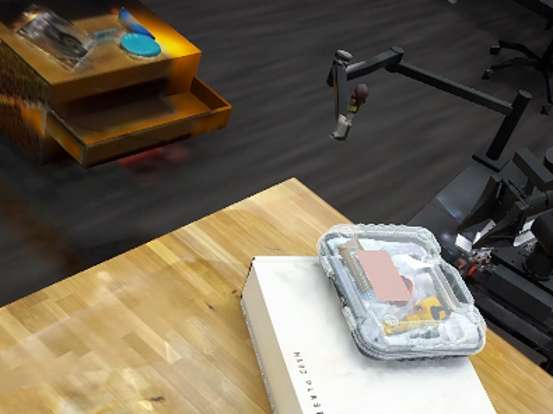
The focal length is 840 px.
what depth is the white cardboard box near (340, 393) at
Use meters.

About 1.28 meters.

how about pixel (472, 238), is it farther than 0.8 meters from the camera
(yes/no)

Yes.

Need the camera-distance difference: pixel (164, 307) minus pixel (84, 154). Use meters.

About -1.15 meters.

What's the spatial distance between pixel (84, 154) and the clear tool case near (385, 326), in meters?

About 1.56 meters.

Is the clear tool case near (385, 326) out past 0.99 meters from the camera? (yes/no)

Yes.

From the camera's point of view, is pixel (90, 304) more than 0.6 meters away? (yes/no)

Yes.

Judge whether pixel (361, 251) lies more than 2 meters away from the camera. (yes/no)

No.

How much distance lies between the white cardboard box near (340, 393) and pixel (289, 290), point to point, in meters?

About 0.22 meters.

